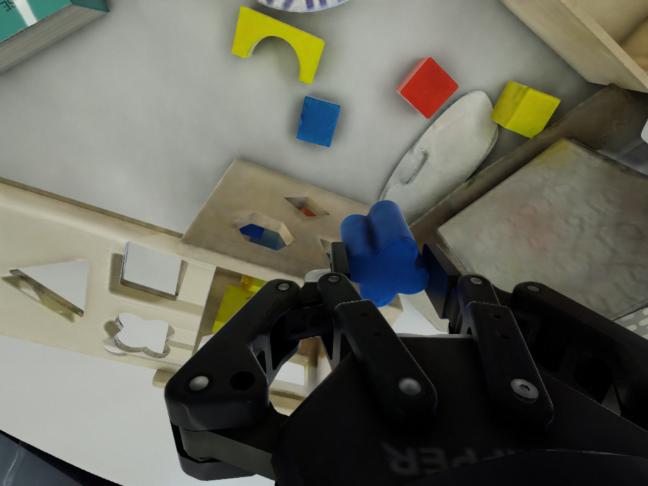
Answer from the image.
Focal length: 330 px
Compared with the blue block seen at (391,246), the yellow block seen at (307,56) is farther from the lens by 3 inches.
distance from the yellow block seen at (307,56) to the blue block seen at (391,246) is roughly 6 inches
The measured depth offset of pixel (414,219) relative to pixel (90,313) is 4 inches.
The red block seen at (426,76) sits 9 inches from the camera.
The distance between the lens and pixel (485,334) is 4 inches.
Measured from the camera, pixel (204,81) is 10 inches away.
